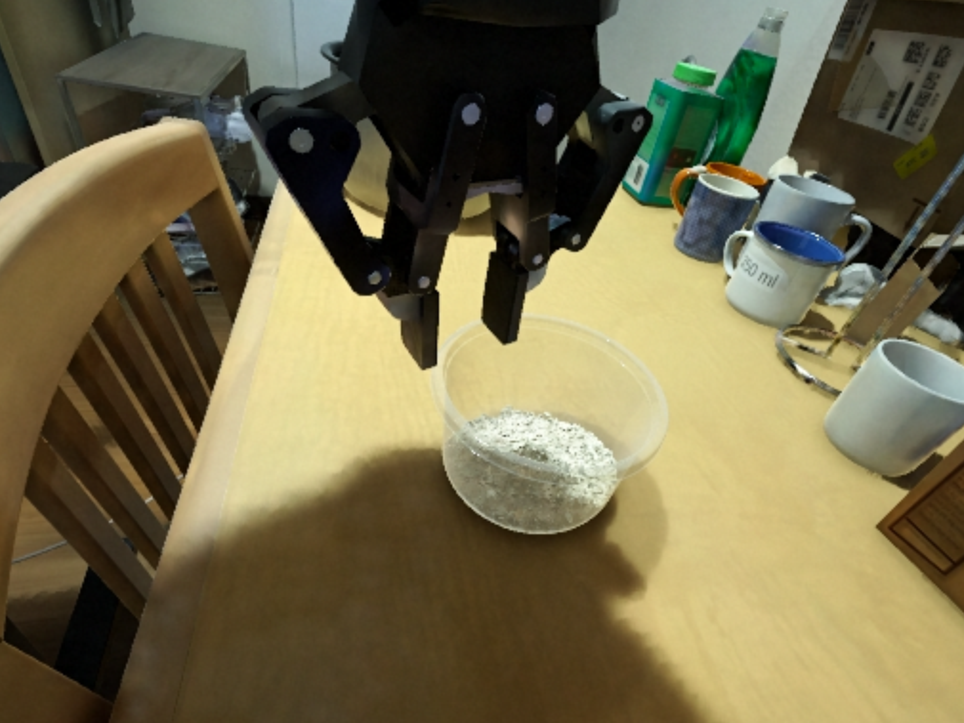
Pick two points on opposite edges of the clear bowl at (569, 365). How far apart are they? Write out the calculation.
Real span ≈ 13.1 cm
Edges: (443, 439), (665, 400)
Apparent span = √((665 − 443)² + (439 − 400)²) = 225 px
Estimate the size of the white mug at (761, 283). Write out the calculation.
Real span ≈ 12.6 cm
Edges: (739, 314), (801, 228)
Apparent span = √((801 − 739)² + (314 − 228)²) = 106 px
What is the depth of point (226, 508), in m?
0.274
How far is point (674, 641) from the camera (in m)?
0.264
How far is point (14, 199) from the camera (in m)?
0.277
